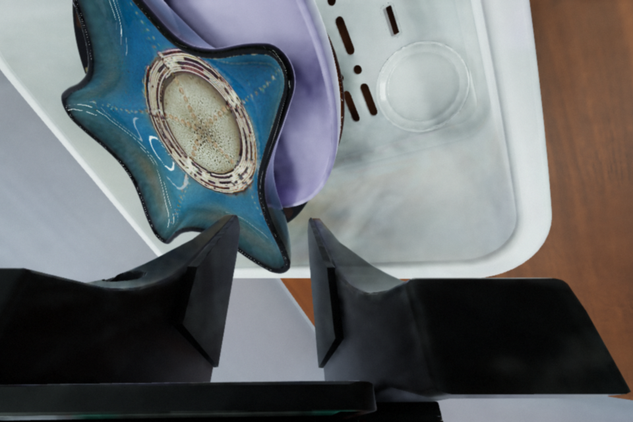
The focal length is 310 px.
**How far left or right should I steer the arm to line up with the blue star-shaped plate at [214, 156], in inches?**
Roughly 2.0 inches left for the blue star-shaped plate at [214, 156].

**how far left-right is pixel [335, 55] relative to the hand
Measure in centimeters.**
Estimate: 4.0 centimeters right.

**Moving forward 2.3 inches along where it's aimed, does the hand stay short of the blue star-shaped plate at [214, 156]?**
Yes.

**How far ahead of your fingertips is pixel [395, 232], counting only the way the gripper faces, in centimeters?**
I'd say 2.9 centimeters.

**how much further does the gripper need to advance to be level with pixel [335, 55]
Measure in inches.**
About 5.6 inches, forward only.

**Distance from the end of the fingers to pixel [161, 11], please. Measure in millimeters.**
118 millimeters from the fingertips.

